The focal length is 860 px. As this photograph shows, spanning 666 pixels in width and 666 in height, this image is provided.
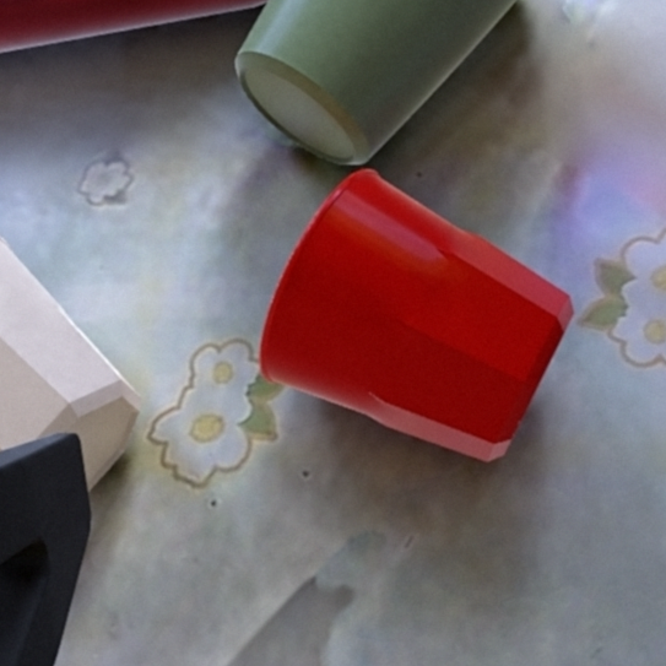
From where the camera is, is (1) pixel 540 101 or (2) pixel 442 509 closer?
(2) pixel 442 509

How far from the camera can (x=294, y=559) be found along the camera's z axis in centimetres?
24.1

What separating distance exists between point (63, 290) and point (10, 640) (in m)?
0.21

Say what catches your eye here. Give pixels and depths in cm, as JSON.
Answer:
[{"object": "small white cup", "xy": [9, 371], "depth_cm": 22.5}, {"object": "red cup", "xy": [409, 279], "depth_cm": 20.7}, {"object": "green cup", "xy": [358, 19], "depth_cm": 24.9}]

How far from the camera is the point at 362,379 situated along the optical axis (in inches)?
8.40

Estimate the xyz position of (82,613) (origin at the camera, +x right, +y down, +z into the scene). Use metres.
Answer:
(-0.070, 0.078, 0.246)

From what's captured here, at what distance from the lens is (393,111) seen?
26.3 centimetres

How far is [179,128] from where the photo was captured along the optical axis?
0.32 meters

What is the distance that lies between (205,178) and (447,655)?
0.18 metres

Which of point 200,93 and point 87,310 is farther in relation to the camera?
point 200,93

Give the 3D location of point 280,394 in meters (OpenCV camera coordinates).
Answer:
(-0.016, 0.018, 0.263)

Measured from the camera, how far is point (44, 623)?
0.10 meters

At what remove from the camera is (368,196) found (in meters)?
0.22

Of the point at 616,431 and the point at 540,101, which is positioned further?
the point at 540,101

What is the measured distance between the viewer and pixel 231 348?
27.3 centimetres

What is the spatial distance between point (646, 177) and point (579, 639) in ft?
0.47

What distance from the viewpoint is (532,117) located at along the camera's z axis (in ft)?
0.95

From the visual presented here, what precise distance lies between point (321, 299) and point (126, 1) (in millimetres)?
164
